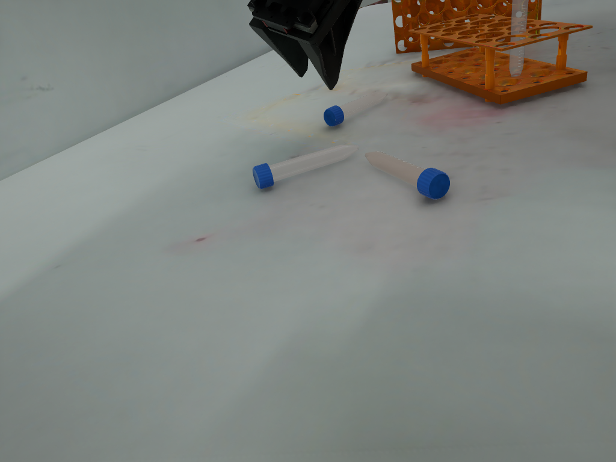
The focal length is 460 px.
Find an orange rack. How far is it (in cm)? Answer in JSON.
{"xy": [526, 86], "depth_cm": 47.5}
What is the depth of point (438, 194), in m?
0.336
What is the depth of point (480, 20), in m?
0.590
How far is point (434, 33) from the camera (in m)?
0.572
